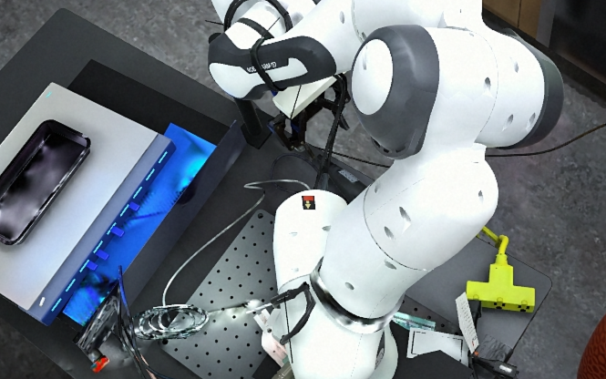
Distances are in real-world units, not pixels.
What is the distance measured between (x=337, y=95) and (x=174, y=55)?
142.3 centimetres

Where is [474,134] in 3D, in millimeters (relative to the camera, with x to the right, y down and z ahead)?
(158, -51, 731)

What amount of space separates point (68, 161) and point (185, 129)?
0.714 feet

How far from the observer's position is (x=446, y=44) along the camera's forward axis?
0.703 metres

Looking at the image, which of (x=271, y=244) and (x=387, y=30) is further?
(x=271, y=244)

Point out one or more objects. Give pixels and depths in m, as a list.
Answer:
- black tray (6, 221): 1.384 m
- yellow power outlet block (518, 300): 1.262 m

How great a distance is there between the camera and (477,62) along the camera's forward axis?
2.322ft

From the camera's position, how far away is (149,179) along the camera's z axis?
1.401 m

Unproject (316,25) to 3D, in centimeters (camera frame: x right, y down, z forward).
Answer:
(1.5, -18.4, 88.2)

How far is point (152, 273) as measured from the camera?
1.429 meters

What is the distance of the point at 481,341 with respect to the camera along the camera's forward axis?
1280 millimetres

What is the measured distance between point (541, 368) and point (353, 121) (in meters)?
0.885

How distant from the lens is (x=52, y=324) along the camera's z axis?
4.674ft

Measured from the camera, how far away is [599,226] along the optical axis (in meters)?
2.099

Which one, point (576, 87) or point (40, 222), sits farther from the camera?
point (576, 87)

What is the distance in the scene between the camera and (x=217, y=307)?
1371 mm

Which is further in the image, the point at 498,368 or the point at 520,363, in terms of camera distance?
the point at 520,363

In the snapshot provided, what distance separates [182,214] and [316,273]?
2.010 ft
